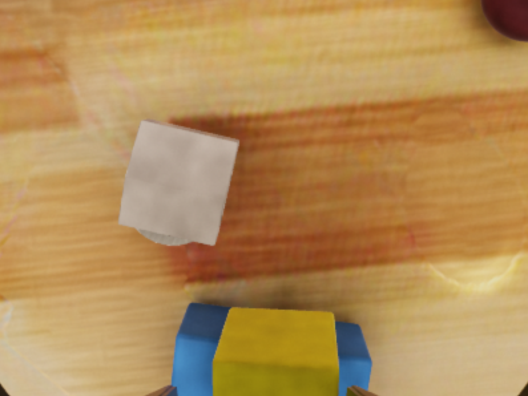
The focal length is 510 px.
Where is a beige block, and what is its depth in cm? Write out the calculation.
Pixel: (190, 170)
Endpoints: (164, 234), (189, 127)
Span in the image = √((189 - 164)² + (234 - 127)²) = 110 px
Actual span ≈ 3.2 cm
Depth = focal length · actual span / span in the image = 510 · 3.2 / 110 = 14.8 cm
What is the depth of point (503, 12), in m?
0.16
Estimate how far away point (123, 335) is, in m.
0.20
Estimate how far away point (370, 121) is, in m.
0.19
